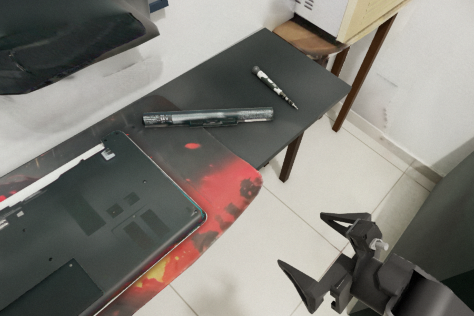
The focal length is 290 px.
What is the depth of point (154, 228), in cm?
47.8
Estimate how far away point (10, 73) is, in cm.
34.9
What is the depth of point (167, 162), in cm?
56.6
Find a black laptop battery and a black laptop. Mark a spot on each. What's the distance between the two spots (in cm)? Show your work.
Black laptop battery: pixel (189, 118), depth ≈ 60.4 cm
Black laptop: pixel (115, 237), depth ≈ 46.4 cm
Difference across the image ≈ 24.3 cm
Depth difference = 60.4 - 46.4 = 14.0 cm
Straight-line distance = √(difference across the image² + depth difference²) = √(24.3² + 14.0²) = 28.0 cm
